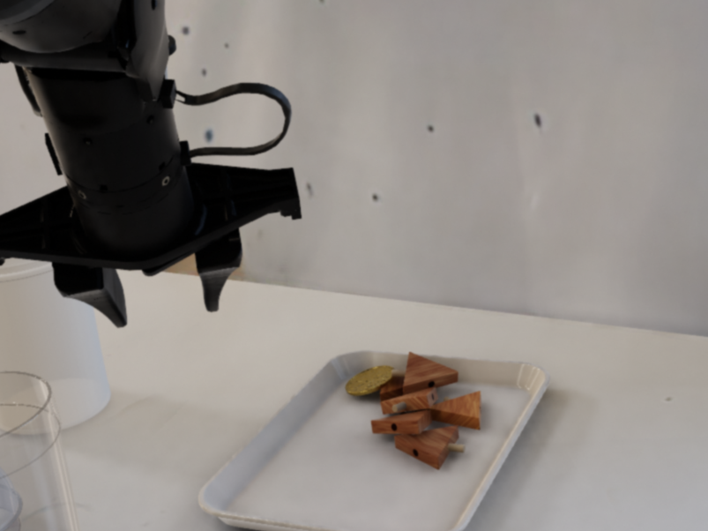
Say whether the gold coin at pixel (374, 377) is located less than 100 cm from the camera that shot this. Reply YES or NO. Answer: YES.
Measure how far the wooden triangle block at pixel (456, 407) and the gold coin at pixel (374, 377) are from each other. (Unit: centimetres) A rough figure will do. Answer: 8 cm.
How much greater is the camera distance to the surface at (156, 354) than to the wooden triangle block at pixel (456, 407)? (Unit: centimetres) A rough figure will do. Answer: 18 cm.
